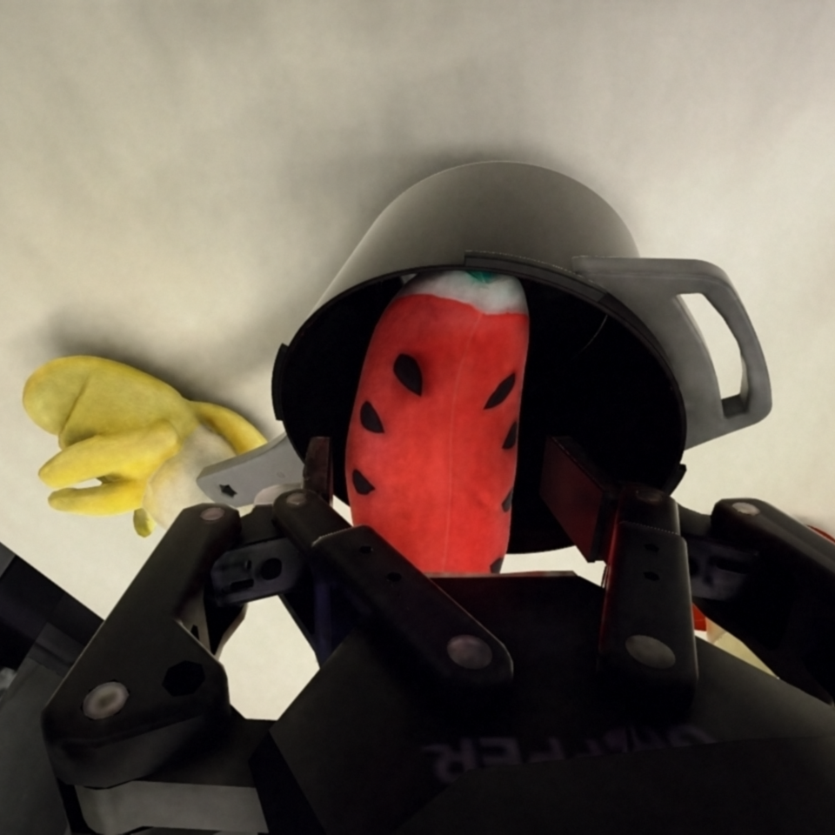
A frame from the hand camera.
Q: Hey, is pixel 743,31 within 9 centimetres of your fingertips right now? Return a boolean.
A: False
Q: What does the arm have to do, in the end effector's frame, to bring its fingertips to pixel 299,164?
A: 4.6 centimetres left, 9.1 centimetres up, 5.7 centimetres forward
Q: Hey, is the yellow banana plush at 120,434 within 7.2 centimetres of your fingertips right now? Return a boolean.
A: False
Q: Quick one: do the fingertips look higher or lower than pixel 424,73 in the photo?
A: Lower
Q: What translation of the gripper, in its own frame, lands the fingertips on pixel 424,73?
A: 0.3 centimetres left, 11.7 centimetres up, 4.0 centimetres forward
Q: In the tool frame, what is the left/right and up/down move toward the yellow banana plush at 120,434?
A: 12.9 centimetres left, 1.7 centimetres down
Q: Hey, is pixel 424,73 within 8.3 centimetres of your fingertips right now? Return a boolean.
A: False
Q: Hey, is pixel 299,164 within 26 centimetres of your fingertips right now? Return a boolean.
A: True
